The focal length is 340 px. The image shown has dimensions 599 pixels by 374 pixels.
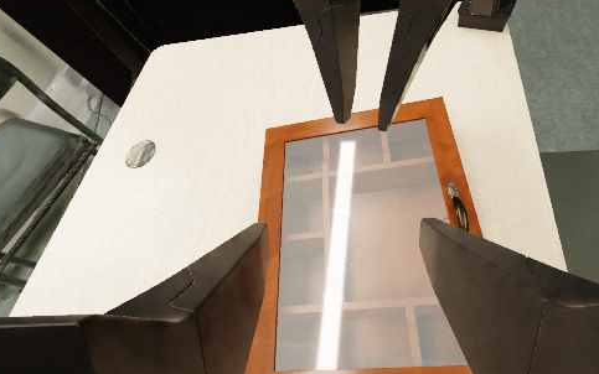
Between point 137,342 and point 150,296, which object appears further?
point 150,296

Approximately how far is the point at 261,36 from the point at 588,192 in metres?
0.548

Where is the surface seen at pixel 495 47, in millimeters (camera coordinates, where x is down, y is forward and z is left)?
(-182, 413, -255)

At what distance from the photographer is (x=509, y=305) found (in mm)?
64

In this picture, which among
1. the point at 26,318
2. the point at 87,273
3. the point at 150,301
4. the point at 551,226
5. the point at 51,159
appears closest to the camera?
the point at 26,318

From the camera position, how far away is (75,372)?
0.036 meters

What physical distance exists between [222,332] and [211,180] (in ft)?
1.302

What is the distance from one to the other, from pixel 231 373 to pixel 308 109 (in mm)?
413

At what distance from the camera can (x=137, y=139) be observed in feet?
1.763

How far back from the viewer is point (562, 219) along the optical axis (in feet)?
1.421

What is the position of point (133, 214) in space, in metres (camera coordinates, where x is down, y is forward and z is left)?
(0.034, 0.464, 0.214)

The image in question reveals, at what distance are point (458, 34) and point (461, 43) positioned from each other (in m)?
0.021

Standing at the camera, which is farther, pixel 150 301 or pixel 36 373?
pixel 150 301

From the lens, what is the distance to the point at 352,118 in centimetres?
35.6

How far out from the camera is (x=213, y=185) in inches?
17.58

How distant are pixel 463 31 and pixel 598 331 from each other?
1.634 ft

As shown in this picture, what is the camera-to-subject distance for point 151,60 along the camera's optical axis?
63.7cm

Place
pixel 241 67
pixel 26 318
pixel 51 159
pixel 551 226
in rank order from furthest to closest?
pixel 51 159, pixel 241 67, pixel 551 226, pixel 26 318

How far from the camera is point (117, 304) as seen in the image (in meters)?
0.406

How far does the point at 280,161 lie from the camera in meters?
0.357

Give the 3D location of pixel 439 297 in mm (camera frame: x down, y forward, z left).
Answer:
(30, 93, -39)

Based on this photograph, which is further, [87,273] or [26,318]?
[87,273]

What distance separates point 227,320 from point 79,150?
44.13 inches
